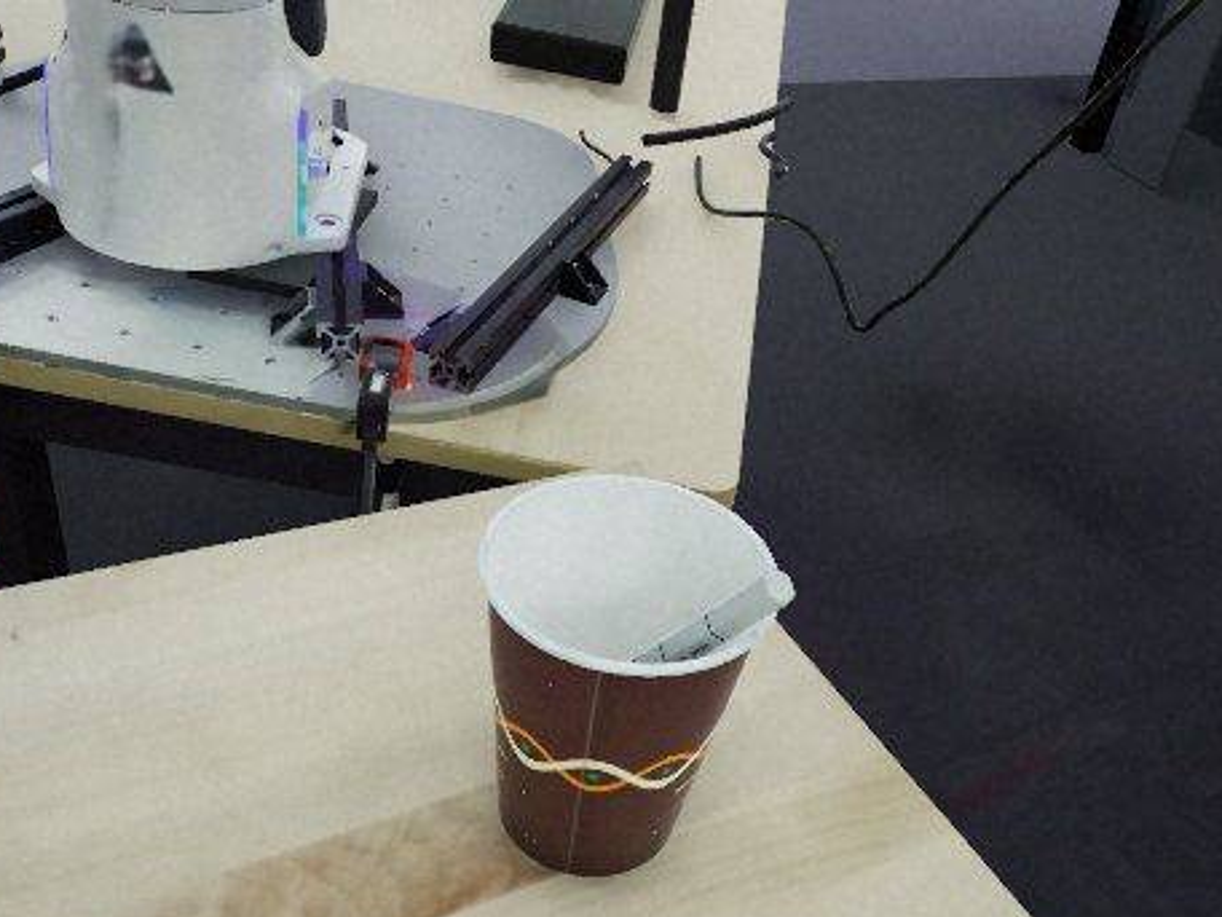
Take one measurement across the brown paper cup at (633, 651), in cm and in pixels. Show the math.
True span ≈ 12.4 cm
Edge pixels: (618, 475), (652, 857)
Apparent span = sqrt((652 - 618)^2 + (857 - 475)^2) = 384 px
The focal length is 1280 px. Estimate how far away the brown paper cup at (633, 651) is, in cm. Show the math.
Distance from the camera = focal length * true span / apparent span = 1280 * 12.4 / 384 = 41.3 cm
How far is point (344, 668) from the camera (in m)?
0.46
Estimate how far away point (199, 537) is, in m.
1.78
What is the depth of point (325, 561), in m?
0.51
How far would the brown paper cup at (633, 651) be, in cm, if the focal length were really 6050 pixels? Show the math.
Distance from the camera = focal length * true span / apparent span = 6050 * 12.4 / 384 = 195.4 cm
